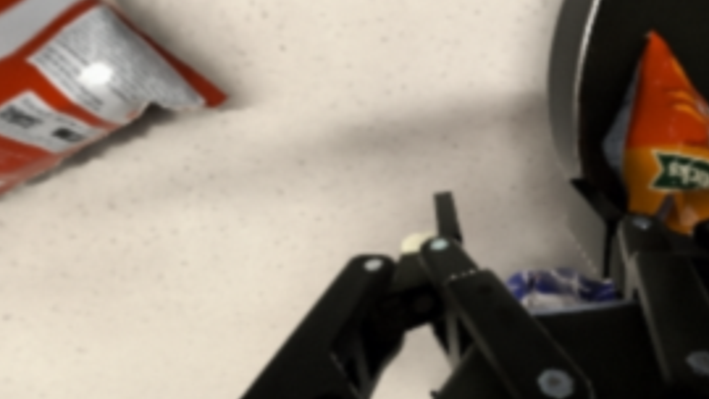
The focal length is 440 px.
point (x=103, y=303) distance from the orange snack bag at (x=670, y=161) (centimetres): 31
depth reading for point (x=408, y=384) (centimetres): 32
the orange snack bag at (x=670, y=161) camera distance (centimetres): 19
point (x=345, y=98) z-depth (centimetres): 24
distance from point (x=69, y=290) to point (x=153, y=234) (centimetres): 5
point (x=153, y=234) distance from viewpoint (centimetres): 26
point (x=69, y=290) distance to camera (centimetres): 27
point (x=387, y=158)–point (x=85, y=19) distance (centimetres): 14
